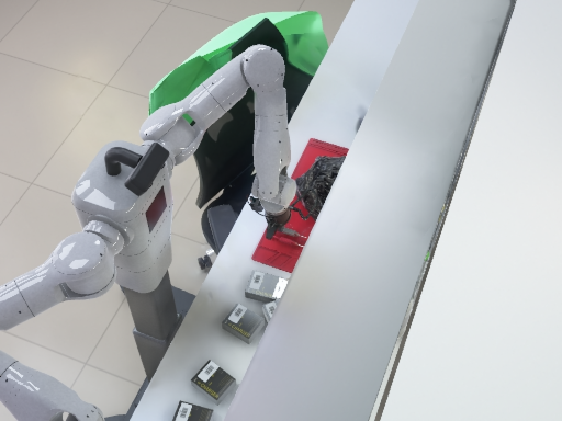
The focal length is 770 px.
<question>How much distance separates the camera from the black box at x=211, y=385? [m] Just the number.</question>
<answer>1.94</answer>
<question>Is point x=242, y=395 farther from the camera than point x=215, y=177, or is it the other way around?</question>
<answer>point x=215, y=177</answer>
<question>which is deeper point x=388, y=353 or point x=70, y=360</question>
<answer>point x=70, y=360</answer>
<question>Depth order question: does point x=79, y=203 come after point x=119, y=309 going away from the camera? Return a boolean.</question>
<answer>False</answer>
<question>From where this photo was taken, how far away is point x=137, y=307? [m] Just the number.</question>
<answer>2.16</answer>
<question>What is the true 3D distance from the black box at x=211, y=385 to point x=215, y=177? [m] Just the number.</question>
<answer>0.91</answer>
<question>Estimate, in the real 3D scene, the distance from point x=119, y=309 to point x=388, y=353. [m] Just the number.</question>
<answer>1.78</answer>
